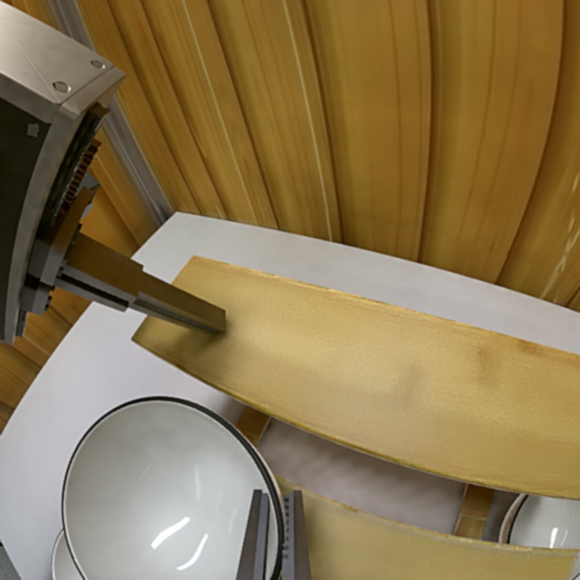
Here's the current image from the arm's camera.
So how far away from us is the spot at 307,495 in this picture? Give it in centimetres. Use a full sentence. The spot at 307,495 has a depth from the camera of 14.6 cm.
From where the camera sits, does the spot at 552,445 lie nearer than the spot at 38,398? Yes.
Is the spot at 151,379 at a shallower depth than the spot at 10,335? No.
Which sits closer to the camera, the spot at 533,511 or the spot at 59,398, in this frame? Use a full sentence. Of the spot at 533,511 and the spot at 59,398, the camera is closer to the spot at 533,511.
